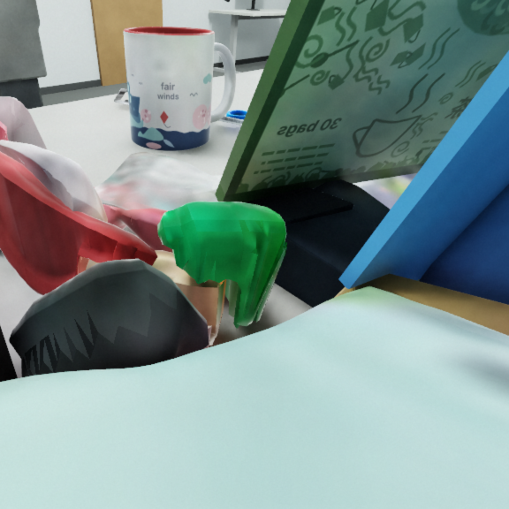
- Which of the bright green spout and the white mug is the camera farther from?
= white mug
- How far away does the white curved sheet sit from the point where this was shot? Report lengths in centimeters. Digits only.
= 14.6
- What is the distance between the white curved sheet at <47, 170> and the white mug at <175, 102>, measured point to point? Report lengths in centimeters. Digits only.
= 20.8
- What gripper opening do I need for the bright green spout? Report lengths in centimeters. Digits only.
= 4.5
